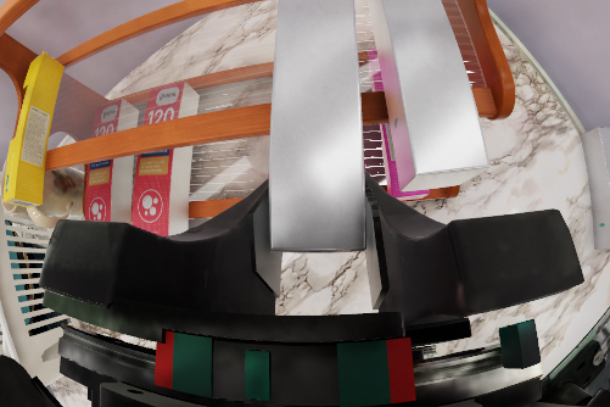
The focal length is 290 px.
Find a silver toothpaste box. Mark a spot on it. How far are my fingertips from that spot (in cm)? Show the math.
Where the fingertips would meet: at (320, 169), depth: about 14.5 cm
Silver toothpaste box: at (319, 140), depth: about 11.5 cm
Ahead = object depth - fingertip depth = 11.5 - 14.5 = -3.0 cm
Right of the fingertips: about 0.1 cm
Down from the fingertips: about -1.1 cm
Total distance = sqrt(ahead^2 + right^2 + down^2) = sqrt((-3.0)^2 + 0.1^2 + (-1.1)^2) = 3.2 cm
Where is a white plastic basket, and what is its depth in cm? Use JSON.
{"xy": [21, 219], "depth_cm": 26.3}
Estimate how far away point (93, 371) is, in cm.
2.8
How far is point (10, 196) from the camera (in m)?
0.145
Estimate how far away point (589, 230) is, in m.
0.303
